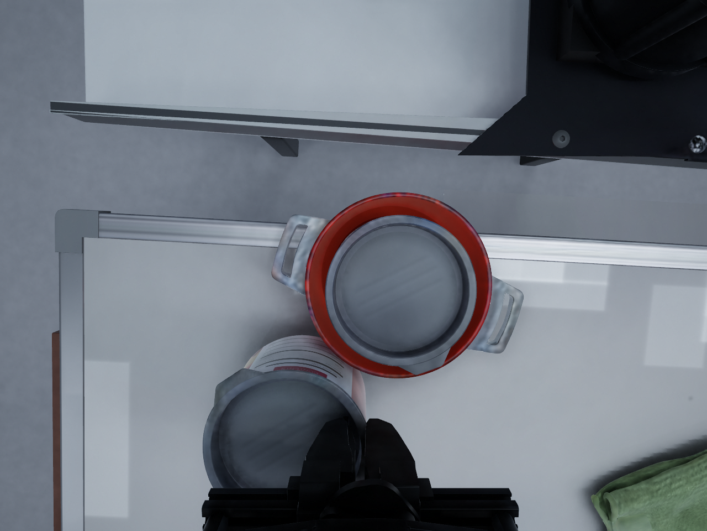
distance from camera to pixel [304, 375] in inches? Reply in plain English. It's about 7.4 in away.
What's the camera's distance to pixel [85, 360] in inches? Reply in plain English. Looks like 10.8 in.
Estimate the distance that separates pixel [85, 360] and pixel [395, 403]. Give it in inches. Reply in plain English. Roughly 7.0 in.
Depth-wise, which is further back, pixel [301, 428] or pixel [427, 212]? Reply in plain English. It would be pixel [427, 212].
Does pixel [671, 479] fall at a range of less than 4.9 in from the camera? Yes or no? no
Distance of pixel [617, 470] from the lens in inches? Reply in plain English. It's roughly 11.2 in from the lens.
how far apart pixel [671, 479] and pixel [301, 428]
Give it in inches. Reply in plain English. approx 8.4 in
distance camera pixel [395, 403]
Give it in inches. Reply in plain English. Roughly 10.9 in from the viewpoint.
